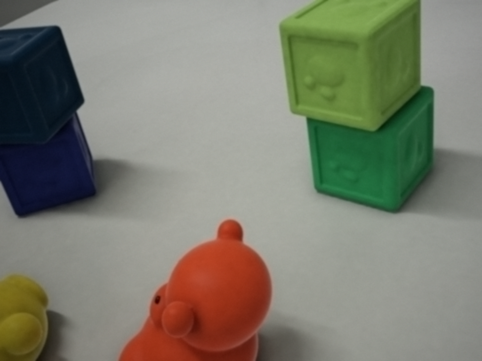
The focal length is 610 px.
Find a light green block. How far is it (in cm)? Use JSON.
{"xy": [331, 57], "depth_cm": 30.4}
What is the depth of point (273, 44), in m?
0.588
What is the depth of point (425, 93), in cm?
33.8
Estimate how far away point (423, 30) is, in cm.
55.7
